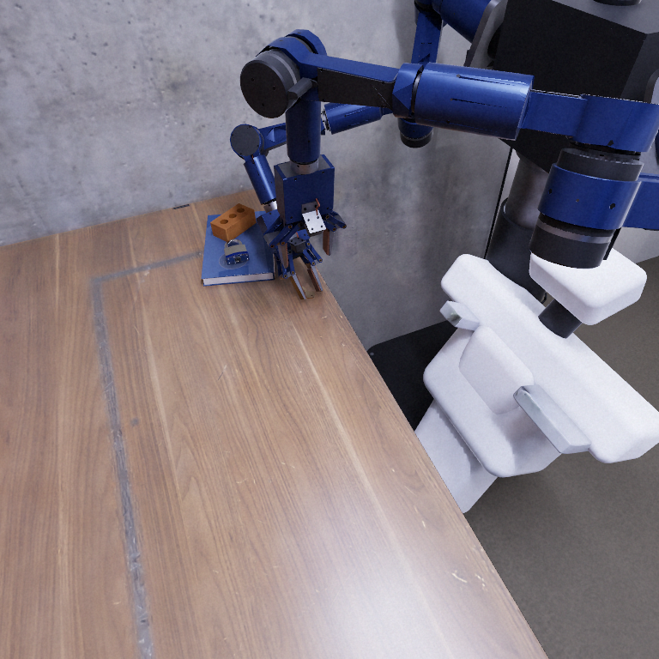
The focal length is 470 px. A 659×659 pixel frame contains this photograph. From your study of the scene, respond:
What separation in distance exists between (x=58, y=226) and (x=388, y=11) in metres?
0.98

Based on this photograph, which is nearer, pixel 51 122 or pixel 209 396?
pixel 209 396

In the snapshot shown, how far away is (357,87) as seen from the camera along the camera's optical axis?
0.51 m

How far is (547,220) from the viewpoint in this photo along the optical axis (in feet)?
1.58

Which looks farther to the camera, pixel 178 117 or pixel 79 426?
pixel 178 117

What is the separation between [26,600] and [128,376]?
0.38 metres

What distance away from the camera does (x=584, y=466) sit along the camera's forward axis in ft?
5.49

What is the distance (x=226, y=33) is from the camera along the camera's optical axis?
41.32 inches

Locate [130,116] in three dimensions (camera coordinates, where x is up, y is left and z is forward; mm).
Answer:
(493, 460, 1090)

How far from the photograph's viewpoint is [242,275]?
3.452ft

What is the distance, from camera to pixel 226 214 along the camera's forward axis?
1137 millimetres

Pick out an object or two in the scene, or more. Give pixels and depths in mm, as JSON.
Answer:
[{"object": "metal lock", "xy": [237, 253], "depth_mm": 1054}, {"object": "brown block", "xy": [229, 220], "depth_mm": 1120}]

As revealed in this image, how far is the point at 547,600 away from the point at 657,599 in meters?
0.33

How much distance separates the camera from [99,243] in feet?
3.85

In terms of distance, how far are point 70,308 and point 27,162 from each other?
0.36m

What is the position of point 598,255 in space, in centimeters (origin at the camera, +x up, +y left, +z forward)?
(7.5, -27.1, 47.4)

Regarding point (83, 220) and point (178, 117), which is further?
point (83, 220)

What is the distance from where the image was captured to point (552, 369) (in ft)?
2.91
